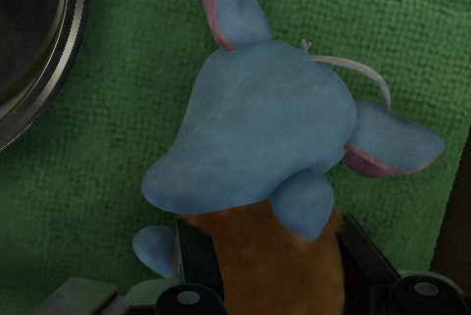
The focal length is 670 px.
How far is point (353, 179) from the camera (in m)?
0.191
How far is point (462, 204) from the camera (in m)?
0.199
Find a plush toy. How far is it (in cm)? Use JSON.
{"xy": [241, 105], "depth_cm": 14.2}
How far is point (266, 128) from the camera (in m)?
0.140
